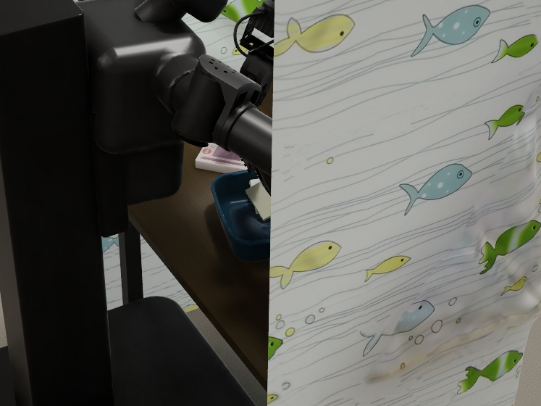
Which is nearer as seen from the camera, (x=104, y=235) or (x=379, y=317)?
(x=379, y=317)

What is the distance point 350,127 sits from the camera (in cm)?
206.5

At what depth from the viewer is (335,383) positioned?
2.400 metres

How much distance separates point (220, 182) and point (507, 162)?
0.724 m

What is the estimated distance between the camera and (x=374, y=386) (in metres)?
2.467

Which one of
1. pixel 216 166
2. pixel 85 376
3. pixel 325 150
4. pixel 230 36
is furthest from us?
pixel 230 36

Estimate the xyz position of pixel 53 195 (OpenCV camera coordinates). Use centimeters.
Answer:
(-40.2, -1.4, 246.3)

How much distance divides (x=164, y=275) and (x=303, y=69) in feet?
5.246

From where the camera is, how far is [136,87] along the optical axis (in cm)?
235.8

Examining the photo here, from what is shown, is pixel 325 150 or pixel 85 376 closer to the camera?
pixel 325 150

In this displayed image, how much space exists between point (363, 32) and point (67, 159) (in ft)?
2.334

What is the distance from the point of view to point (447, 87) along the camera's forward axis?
2135 millimetres

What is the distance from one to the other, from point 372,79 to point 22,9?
0.655 m

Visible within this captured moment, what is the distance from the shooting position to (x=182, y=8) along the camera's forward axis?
2.385 m

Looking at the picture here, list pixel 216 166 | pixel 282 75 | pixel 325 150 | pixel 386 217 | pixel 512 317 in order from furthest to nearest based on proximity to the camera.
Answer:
pixel 216 166, pixel 512 317, pixel 386 217, pixel 325 150, pixel 282 75

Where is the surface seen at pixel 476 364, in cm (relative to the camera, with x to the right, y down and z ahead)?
(40.4, 31.7, 260.6)

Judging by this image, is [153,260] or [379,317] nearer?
[379,317]

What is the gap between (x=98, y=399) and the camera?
282.2 cm

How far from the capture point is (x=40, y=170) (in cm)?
241.5

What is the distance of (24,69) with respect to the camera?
228.2cm

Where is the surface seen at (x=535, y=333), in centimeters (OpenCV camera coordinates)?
(72.7, 35.9, 363.8)

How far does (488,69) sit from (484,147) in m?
0.158

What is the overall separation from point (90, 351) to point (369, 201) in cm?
82.4
